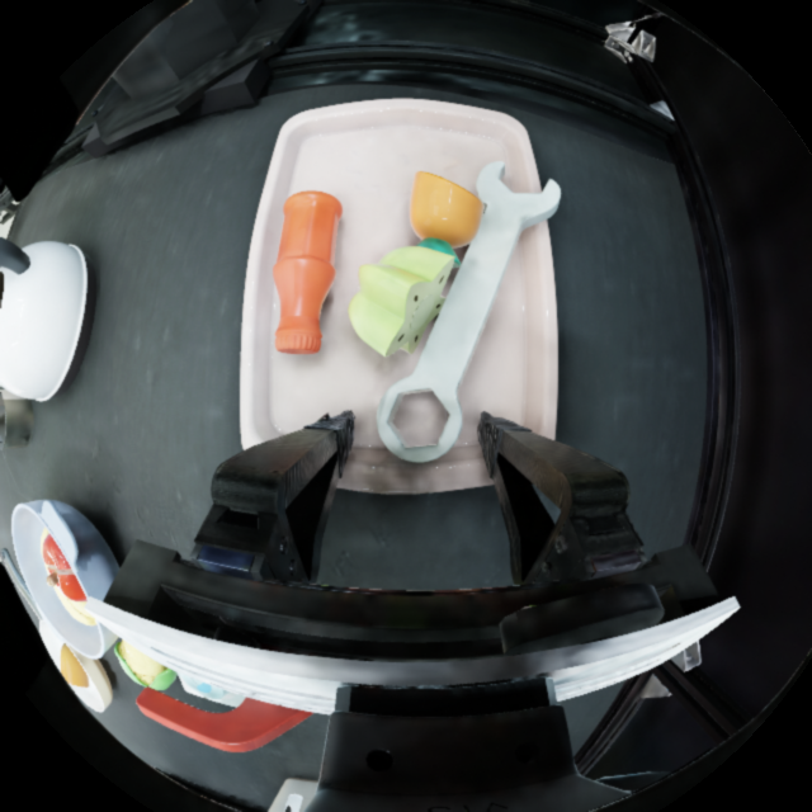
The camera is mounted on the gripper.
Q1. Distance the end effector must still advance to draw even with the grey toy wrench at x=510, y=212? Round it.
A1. 4 centimeters.

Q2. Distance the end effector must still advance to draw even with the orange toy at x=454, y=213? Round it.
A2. 2 centimeters.

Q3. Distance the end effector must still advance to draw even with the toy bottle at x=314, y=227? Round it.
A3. 2 centimeters.

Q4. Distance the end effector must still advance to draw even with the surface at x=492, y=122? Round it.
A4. 8 centimeters.

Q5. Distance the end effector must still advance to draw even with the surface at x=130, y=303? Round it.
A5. 4 centimeters.

